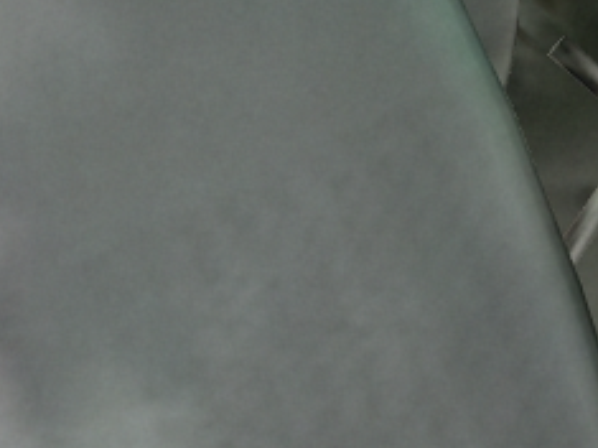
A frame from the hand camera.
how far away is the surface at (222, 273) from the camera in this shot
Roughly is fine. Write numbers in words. Ten centimetres
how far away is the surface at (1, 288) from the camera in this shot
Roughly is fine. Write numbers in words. Ten centimetres
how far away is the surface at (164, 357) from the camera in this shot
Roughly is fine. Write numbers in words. Ten centimetres
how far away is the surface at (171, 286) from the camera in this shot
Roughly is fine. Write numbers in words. Ten centimetres
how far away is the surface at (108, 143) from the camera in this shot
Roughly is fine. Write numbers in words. Ten centimetres
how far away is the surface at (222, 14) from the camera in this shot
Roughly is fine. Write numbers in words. Ten centimetres
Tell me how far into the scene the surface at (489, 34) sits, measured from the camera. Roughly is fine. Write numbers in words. Eighty centimetres
